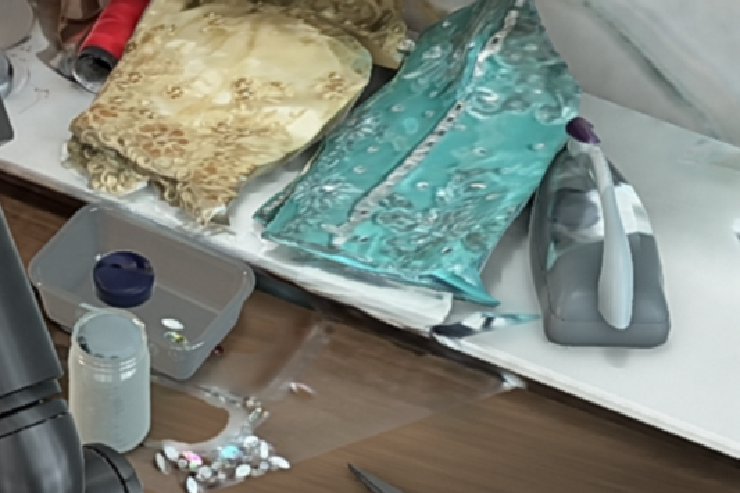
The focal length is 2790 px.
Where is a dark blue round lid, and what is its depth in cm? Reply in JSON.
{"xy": [132, 282], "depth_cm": 236.4}
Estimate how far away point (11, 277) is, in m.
1.69
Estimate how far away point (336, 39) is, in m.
2.49
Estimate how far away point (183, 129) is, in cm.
239.8
